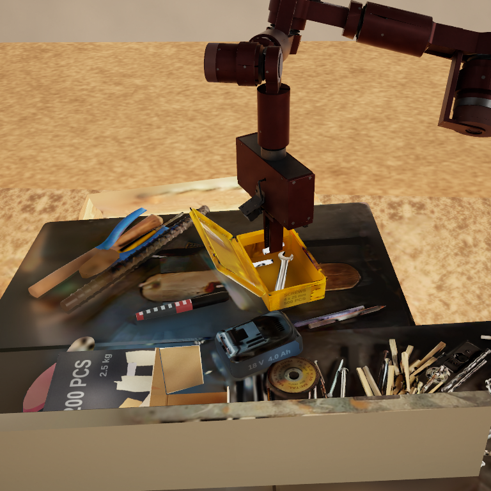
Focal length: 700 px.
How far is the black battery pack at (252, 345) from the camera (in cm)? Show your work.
True size ~ 11.8 cm
Edge pixels: (221, 358), (295, 327)
Apparent size = sqrt((295 - 221)**2 + (358 - 327)**2) = 80 px
Distance = focal length * true size / apparent size = 700 * 11.8 / 80 = 103.2 cm
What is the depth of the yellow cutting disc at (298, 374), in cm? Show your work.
True size ~ 7.5 cm
Edge pixels: (267, 374), (319, 374)
Apparent size = 319 - 267 = 52 px
Distance = focal length * true size / apparent size = 700 * 7.5 / 52 = 101.0 cm
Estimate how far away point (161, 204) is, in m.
2.329
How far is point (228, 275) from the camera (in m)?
1.063
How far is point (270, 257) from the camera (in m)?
1.251
